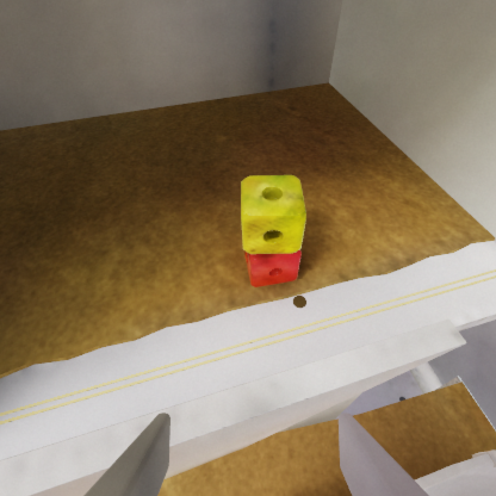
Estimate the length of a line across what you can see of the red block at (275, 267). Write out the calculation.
True span ~ 3.5 cm
Opposite edges: (248, 268), (299, 267)
Span in pixels = sqrt((299 - 248)**2 + (268 - 267)**2) = 51 px
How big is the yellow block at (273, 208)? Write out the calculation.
True span ~ 4.8 cm
Opposite edges: (273, 175), (273, 253)
Span in pixels = 253 - 175 = 78 px
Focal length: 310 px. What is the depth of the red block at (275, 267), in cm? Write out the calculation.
Distance = focal length * true span / span in pixels = 310 * 3.5 / 51 = 21.3 cm
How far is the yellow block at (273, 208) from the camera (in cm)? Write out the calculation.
Distance = focal length * true span / span in pixels = 310 * 4.8 / 78 = 19.1 cm
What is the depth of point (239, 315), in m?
0.20
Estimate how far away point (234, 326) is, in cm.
20.0
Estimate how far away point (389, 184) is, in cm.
29.0
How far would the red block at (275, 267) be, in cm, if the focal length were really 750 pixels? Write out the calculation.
Distance = focal length * true span / span in pixels = 750 * 3.5 / 51 = 51.5 cm
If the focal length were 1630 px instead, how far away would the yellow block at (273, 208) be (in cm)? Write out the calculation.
Distance = focal length * true span / span in pixels = 1630 * 4.8 / 78 = 100.3 cm
